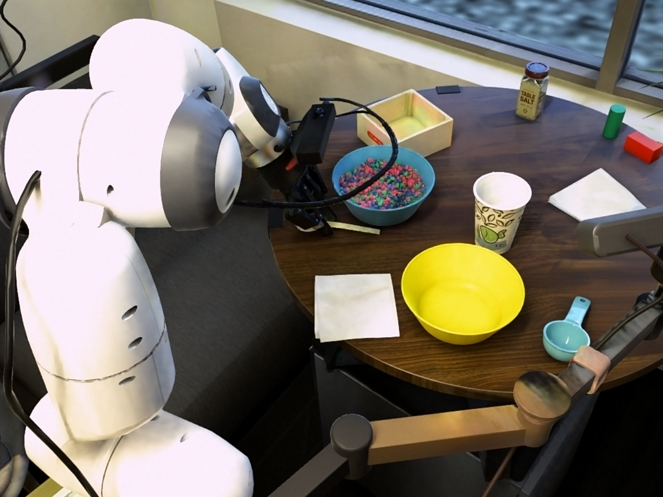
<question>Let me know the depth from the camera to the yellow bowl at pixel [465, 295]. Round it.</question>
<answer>Depth: 106 cm.</answer>
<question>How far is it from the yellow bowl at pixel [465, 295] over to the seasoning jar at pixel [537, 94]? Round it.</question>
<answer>Close to 50 cm.</answer>
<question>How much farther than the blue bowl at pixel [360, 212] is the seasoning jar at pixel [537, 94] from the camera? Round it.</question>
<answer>Just about 19 cm.</answer>
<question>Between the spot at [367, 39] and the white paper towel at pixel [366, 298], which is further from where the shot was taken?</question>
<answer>Farther: the spot at [367, 39]</answer>
